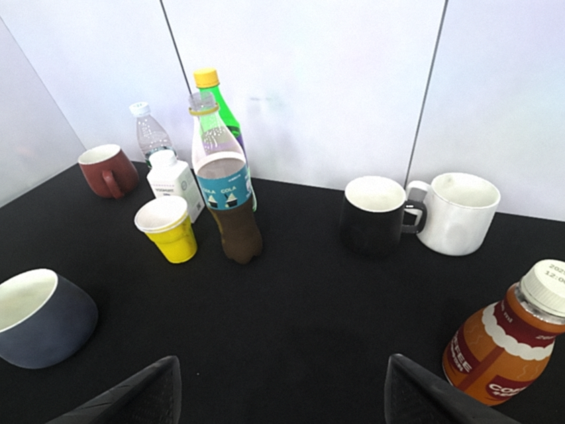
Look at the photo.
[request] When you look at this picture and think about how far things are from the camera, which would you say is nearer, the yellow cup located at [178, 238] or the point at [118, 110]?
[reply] yellow cup located at [178, 238]
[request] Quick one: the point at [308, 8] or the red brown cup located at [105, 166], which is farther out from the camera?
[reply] red brown cup located at [105, 166]
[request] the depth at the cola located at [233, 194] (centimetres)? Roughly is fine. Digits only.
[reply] 33
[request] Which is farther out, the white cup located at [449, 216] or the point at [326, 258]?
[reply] point at [326, 258]
